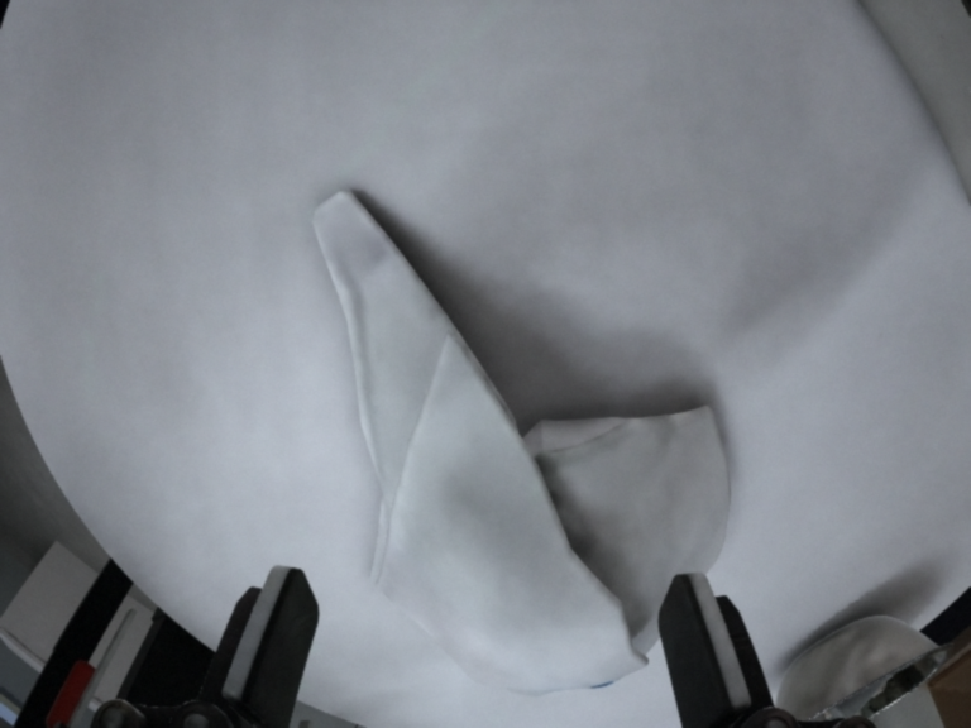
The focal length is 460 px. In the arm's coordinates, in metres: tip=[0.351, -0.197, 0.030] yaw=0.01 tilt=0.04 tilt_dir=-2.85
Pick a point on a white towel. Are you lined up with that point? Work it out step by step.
White towel: at (462, 512)
Going straight down, the gripper lands at: (489, 498)
Offset right in the image ≈ -0.009 m
Offset up in the image ≈ -0.010 m
Image right, in the arm's axes = (cos(yaw), sin(yaw)) = (cos(0.01), sin(0.01)) = (1.000, 0.010)
Image up, in the arm's axes = (-sin(yaw), cos(yaw)) = (-0.010, 1.000)
Move = offset right × image right + offset up × image up = -0.009 × (1.000, 0.010) + (-0.010) × (-0.010, 1.000) = (-0.009, -0.010) m
Goal = tip + move = (0.351, -0.197) + (-0.009, -0.010) = (0.342, -0.207) m
Length of the move = √((-0.009)² + (-0.010)²) = 0.013 m
Lined up (within 0.02 m)? 0.013 < 0.02, so yes
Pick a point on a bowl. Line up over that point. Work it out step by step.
Bowl: at (847, 657)
Going straight down, the gripper lands at: (489, 498)
Offset right in the image ≈ 0.275 m
Offset up in the image ≈ -0.210 m
Image right, in the arm's axes = (cos(yaw), sin(yaw)) = (cos(0.01), sin(0.01)) = (1.000, 0.010)
Image up, in the arm's axes = (-sin(yaw), cos(yaw)) = (-0.010, 1.000)
Move = offset right × image right + offset up × image up = 0.275 × (1.000, 0.010) + (-0.210) × (-0.010, 1.000) = (0.277, -0.207) m
Goal = tip + move = (0.351, -0.197) + (0.277, -0.207) = (0.628, -0.404) m
Length of the move = √(0.277² + (-0.207)²) = 0.346 m
Lined up already (within 0.02 m)? 0.346 ≥ 0.02, so no
